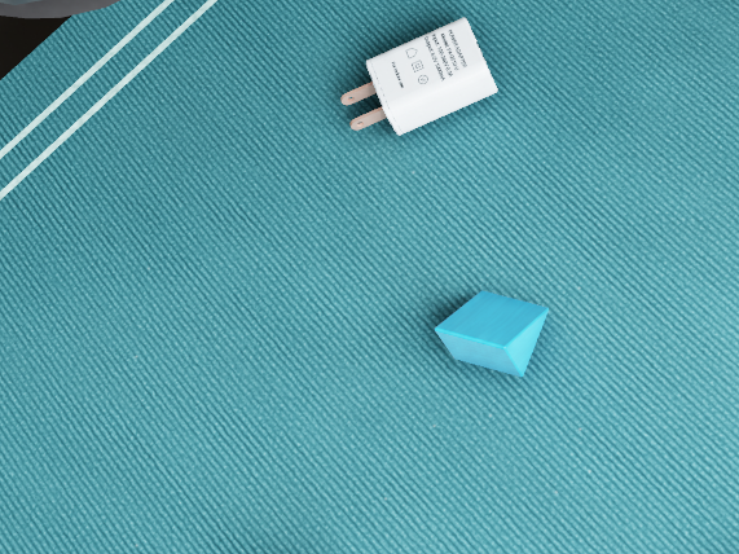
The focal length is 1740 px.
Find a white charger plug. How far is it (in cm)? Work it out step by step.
Location: (417, 75)
Endpoints: (397, 46), (430, 121)
Apparent size = sqrt((430 - 397)**2 + (121 - 46)**2) = 82 px
True size ~ 3.2 cm
Depth = focal length * true size / apparent size = 1740 * 3.2 / 82 = 67.9 cm
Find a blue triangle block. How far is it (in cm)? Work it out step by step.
Location: (470, 330)
Endpoints: (447, 318), (535, 342)
Apparent size = sqrt((535 - 447)**2 + (342 - 318)**2) = 91 px
True size ~ 3.3 cm
Depth = focal length * true size / apparent size = 1740 * 3.3 / 91 = 63.1 cm
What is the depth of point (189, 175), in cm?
69.2
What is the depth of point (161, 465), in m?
0.637
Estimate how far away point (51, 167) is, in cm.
70.8
